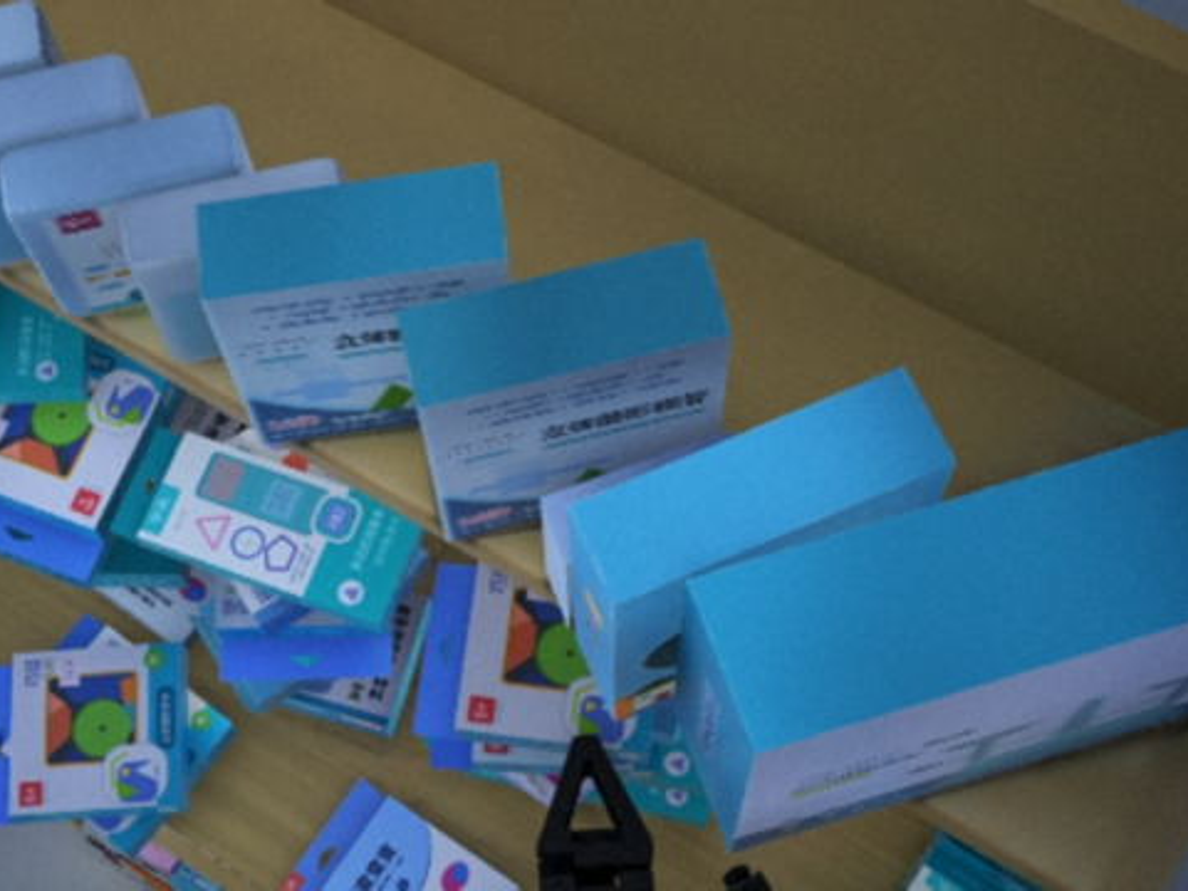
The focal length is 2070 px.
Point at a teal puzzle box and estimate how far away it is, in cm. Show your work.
Pixel: (124, 736)
Opposite edges: (76, 648), (88, 819)
Span in the image = sqrt((88 - 76)^2 + (819 - 648)^2) = 171 px
Real span: about 11.9 cm
Depth = focal length * real span / span in the image = 2070 * 11.9 / 171 = 144.1 cm
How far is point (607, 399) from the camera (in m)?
1.04
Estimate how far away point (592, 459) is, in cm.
110.5
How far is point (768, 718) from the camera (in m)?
0.89
